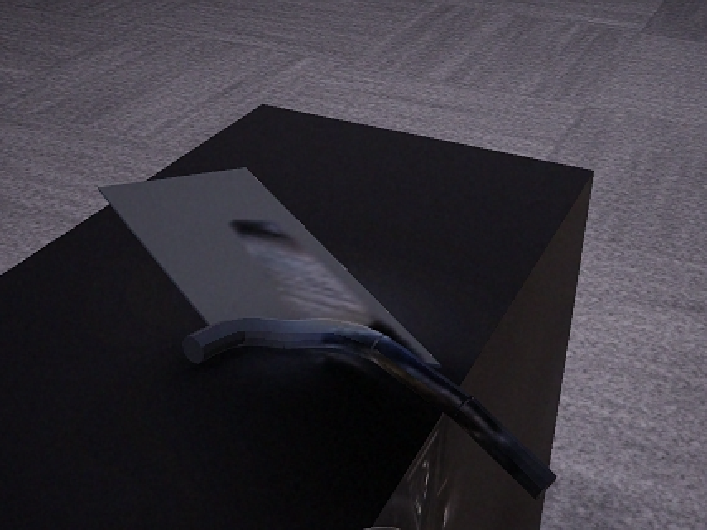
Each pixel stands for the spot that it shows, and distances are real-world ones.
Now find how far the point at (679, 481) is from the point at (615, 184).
83 centimeters.
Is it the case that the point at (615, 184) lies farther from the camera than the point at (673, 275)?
Yes.
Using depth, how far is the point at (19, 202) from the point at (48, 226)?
11 centimeters.
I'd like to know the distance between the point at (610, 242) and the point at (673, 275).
13 centimeters.
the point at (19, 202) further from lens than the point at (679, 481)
Yes.
